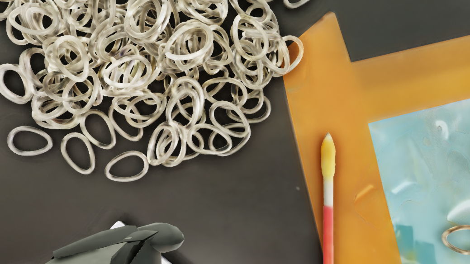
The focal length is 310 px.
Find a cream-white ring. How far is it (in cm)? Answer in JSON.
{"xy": [116, 84], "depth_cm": 19.2}
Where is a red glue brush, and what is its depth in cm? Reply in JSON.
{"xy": [329, 169], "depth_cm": 20.3}
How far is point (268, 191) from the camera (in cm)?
21.2
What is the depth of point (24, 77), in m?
0.20
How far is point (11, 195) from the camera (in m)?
0.21
